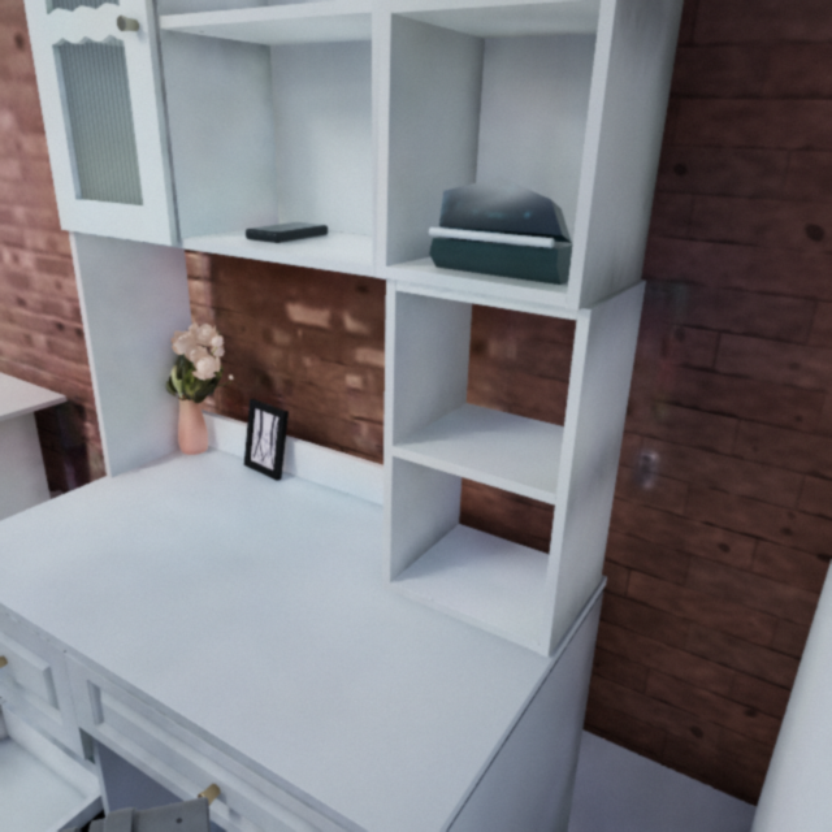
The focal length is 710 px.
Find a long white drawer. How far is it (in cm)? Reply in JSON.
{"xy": [181, 752], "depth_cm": 92.8}
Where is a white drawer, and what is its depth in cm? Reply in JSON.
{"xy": [24, 687], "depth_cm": 117.1}
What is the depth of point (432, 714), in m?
0.904
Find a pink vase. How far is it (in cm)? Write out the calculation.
Location: (193, 445)
Edges: (193, 400), (193, 454)
Size in pixels = 454 − 400 = 54 px
True size ≈ 12.6 cm
Depth = focal length × true size / size in pixels = 710 × 12.6 / 54 = 165.7 cm
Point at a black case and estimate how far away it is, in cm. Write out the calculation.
Location: (264, 234)
Edges: (247, 238), (327, 227)
Size in pixels = √((327 − 247)² + (238 − 227)²) = 81 px
True size ≈ 14.0 cm
Depth = focal length × true size / size in pixels = 710 × 14.0 / 81 = 122.7 cm
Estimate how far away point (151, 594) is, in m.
1.119
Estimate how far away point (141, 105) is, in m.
1.083
